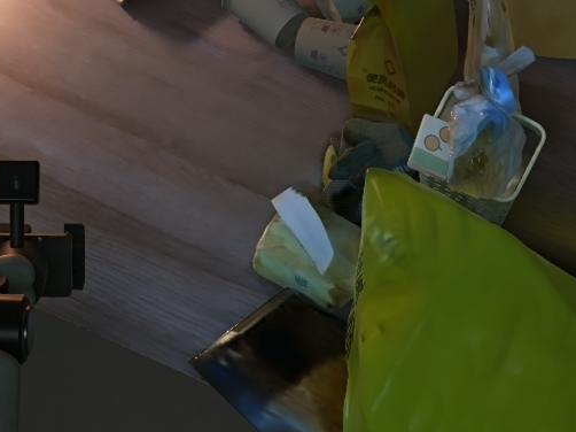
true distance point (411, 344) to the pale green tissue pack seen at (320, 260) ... 0.2 m.
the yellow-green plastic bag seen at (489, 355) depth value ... 2.0 m.
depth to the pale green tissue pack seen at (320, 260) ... 2.2 m.
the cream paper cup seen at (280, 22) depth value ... 2.4 m.
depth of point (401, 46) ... 2.3 m.
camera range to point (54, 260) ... 2.1 m.
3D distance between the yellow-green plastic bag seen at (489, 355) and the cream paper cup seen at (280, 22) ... 0.6 m.
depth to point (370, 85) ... 2.4 m.
